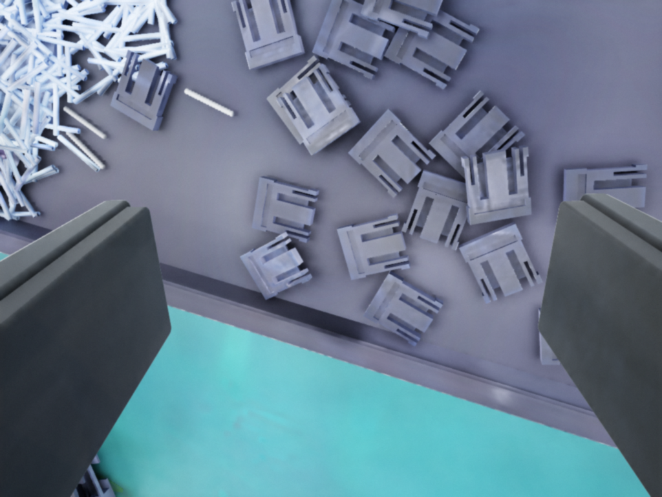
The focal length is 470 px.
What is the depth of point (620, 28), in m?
0.128
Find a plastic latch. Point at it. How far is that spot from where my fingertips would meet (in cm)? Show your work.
Where the fingertips would meet: pixel (352, 269), depth ~ 7.4 cm
Plastic latch: pixel (322, 127), depth ~ 14.8 cm
Forward = object depth - fingertip depth = 14.8 - 7.4 = 7.4 cm
Right of the fingertips ~ -0.6 cm
Down from the fingertips ~ -4.2 cm
Straight-line distance = sqrt(forward**2 + right**2 + down**2) = sqrt(7.4**2 + (-0.6)**2 + (-4.2)**2) = 8.5 cm
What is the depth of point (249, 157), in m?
0.164
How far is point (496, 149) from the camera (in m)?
0.140
